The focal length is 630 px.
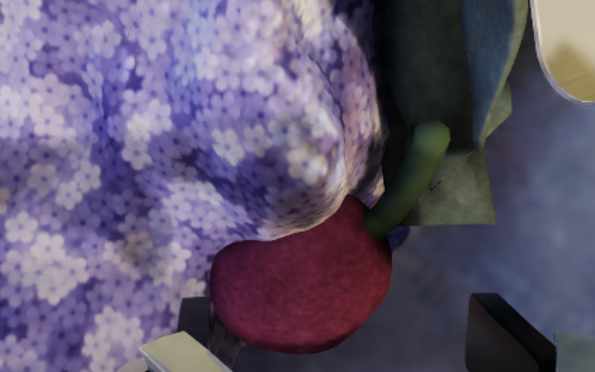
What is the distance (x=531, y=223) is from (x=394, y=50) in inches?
2.97

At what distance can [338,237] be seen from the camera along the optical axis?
0.180 m

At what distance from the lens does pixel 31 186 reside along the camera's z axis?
0.595ft

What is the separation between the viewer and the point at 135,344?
0.594ft

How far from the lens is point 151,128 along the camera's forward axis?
0.545 feet

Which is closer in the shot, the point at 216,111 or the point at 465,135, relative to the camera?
the point at 216,111

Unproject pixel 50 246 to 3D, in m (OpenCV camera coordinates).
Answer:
(-0.072, 0.018, 0.178)

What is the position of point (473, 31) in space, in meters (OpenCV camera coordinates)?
(0.041, -0.036, 0.149)

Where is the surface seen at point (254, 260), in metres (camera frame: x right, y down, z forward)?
(-0.012, 0.021, 0.181)

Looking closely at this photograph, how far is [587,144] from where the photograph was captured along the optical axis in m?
0.174

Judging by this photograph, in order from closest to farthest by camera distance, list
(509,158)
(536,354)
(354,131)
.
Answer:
(536,354) < (354,131) < (509,158)

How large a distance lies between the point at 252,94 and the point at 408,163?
0.048 m

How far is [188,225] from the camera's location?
182mm

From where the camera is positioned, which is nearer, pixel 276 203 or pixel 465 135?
pixel 276 203

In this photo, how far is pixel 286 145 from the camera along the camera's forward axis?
145 millimetres

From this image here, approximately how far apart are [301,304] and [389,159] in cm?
5.3

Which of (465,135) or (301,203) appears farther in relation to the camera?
(465,135)

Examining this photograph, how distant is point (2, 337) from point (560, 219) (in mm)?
165

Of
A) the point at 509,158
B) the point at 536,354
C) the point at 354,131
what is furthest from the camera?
the point at 509,158

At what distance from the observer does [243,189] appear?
16.0 cm

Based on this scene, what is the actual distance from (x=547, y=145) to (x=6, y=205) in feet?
0.526

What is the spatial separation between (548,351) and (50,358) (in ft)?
0.415

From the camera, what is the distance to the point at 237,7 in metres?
0.139
